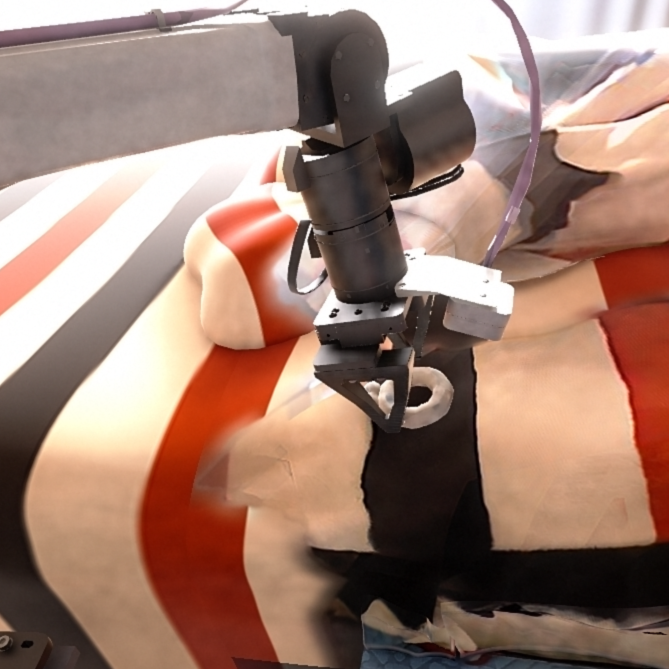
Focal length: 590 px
* **the cream ring located at <423, 373> camera distance:** 49.5 cm
* **the surface at <657, 233> minus the surface at <56, 75> depth:** 37.5 cm
* **greater camera distance (the surface at <35, 88>, the surface at <253, 548>):** The surface at <253, 548>
* **the surface at <244, 559> vs the surface at <129, 32> nearer:** The surface at <129, 32>
* **lens-to-surface at <158, 269> distance:** 77.7 cm
